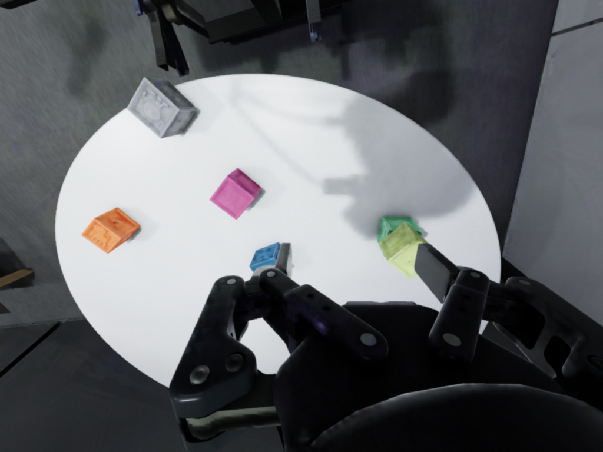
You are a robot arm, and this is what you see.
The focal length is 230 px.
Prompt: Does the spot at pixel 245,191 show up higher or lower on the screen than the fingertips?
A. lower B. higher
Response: B.

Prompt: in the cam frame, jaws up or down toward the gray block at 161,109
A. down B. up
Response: B.

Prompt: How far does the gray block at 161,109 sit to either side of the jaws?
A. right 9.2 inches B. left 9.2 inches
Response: B.

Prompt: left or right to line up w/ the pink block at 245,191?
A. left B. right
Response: A.

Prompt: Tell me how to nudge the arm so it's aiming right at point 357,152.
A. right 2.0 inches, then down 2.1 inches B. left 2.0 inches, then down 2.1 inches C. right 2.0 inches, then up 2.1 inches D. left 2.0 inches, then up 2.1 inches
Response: C.

